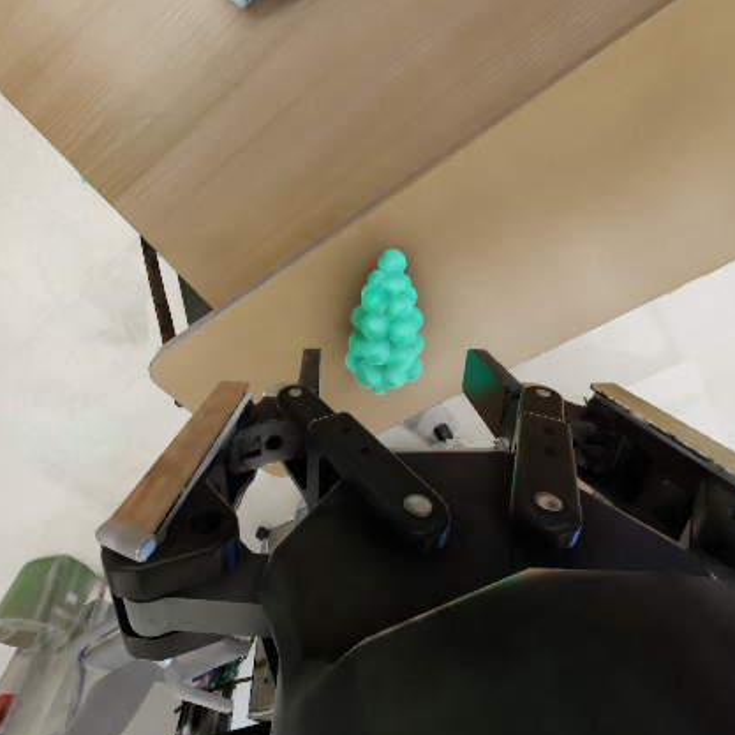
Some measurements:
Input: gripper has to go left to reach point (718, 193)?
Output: No.
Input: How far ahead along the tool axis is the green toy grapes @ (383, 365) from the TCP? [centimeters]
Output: Roughly 3 cm.
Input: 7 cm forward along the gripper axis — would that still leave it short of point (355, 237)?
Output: No.
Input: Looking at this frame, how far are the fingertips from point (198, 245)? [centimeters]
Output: Roughly 24 cm.
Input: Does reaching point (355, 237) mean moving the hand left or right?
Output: Left.
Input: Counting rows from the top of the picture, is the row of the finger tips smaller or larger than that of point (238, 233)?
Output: Larger.
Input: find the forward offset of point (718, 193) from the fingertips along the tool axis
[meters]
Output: Roughly 0.05 m.
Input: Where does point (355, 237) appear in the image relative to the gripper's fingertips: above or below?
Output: Above.
